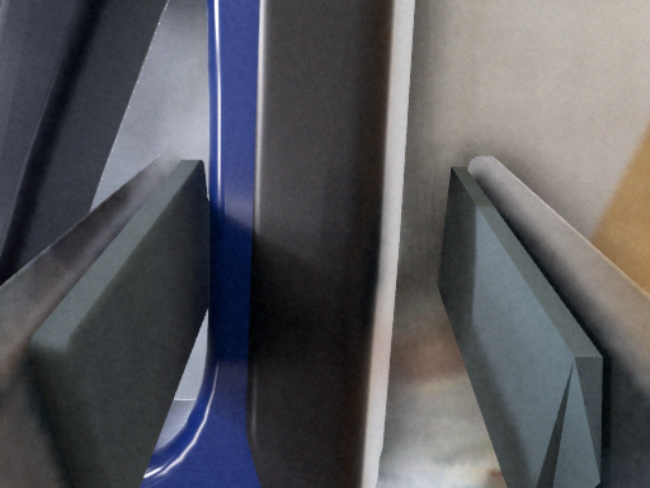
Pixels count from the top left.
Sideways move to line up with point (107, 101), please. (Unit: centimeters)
left 3.5 centimeters
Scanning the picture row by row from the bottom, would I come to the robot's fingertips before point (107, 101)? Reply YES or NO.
YES
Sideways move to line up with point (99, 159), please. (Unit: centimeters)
left 3.9 centimeters
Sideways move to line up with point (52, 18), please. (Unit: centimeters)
left 3.8 centimeters
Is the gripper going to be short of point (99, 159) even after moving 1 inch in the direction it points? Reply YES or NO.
NO
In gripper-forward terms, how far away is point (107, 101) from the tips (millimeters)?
around 11 millimeters
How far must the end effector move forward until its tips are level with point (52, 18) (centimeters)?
around 0.5 centimeters
